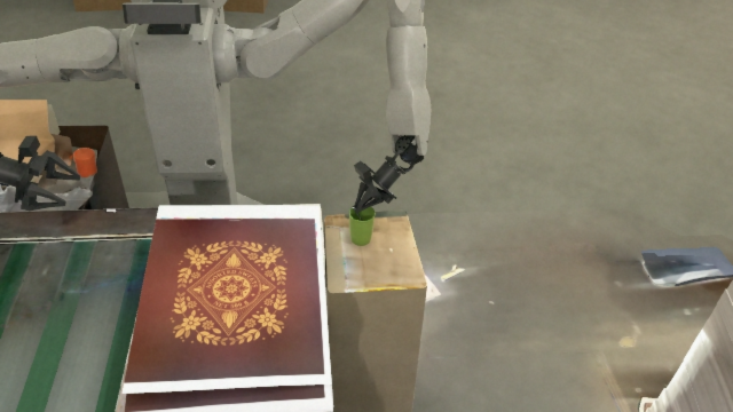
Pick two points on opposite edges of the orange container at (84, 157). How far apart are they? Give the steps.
True size: about 8.8 cm
Opposite edges: (83, 147), (87, 177)
Apparent size = sqrt((87 - 83)^2 + (177 - 147)^2) = 30 px
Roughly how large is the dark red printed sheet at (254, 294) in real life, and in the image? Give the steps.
True size: about 38.6 cm
Opposite edges: (139, 300), (325, 291)
Apparent size = sqrt((325 - 139)^2 + (300 - 291)^2) = 186 px
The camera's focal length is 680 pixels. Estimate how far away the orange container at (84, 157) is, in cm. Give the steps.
Distance from the camera = focal length * true size / apparent size = 680 * 8.8 / 30 = 199.5 cm
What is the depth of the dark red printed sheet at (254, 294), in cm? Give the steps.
Distance from the camera = focal length * true size / apparent size = 680 * 38.6 / 186 = 141.1 cm
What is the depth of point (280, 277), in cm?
149.2
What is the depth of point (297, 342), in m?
1.363
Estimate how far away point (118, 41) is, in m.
1.780
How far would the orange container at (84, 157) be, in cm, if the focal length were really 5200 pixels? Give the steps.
Distance from the camera = focal length * true size / apparent size = 5200 * 8.8 / 30 = 1525.3 cm
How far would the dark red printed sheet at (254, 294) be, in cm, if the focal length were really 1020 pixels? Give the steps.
Distance from the camera = focal length * true size / apparent size = 1020 * 38.6 / 186 = 211.7 cm
